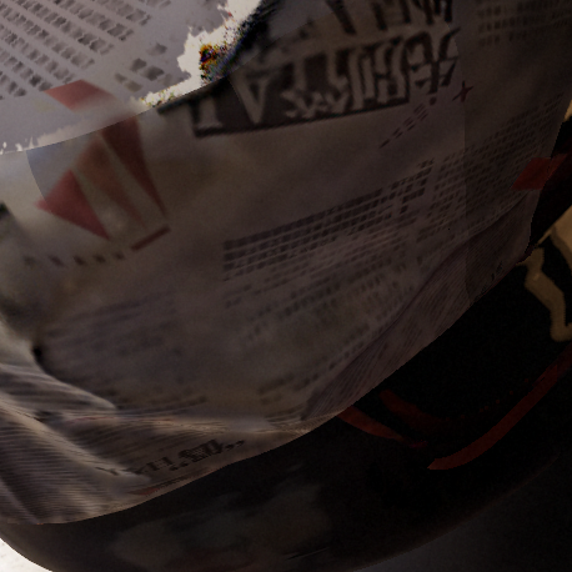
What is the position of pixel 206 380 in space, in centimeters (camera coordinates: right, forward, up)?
(-2.4, 18.9, -2.9)

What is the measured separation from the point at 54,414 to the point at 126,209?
8.0 cm

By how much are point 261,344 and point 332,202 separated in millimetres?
52

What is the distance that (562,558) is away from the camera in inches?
39.56

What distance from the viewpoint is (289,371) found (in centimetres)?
19.9

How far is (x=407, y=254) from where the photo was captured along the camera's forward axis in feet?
0.757

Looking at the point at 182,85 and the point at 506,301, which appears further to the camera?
the point at 506,301

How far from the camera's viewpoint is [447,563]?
104.9cm

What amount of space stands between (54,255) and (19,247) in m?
0.010

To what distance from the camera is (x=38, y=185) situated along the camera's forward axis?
0.497 feet

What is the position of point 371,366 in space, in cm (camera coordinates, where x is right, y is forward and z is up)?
(3.3, 24.3, -3.2)

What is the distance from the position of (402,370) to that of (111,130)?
0.933 ft

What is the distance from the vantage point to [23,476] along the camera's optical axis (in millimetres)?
257

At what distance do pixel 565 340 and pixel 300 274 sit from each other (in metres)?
0.363

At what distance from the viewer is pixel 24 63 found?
154 millimetres

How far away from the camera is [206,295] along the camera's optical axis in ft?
0.600

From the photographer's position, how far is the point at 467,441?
0.474 metres

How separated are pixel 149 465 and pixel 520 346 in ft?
0.991

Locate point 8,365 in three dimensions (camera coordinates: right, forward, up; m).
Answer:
(-0.080, 0.171, -0.026)
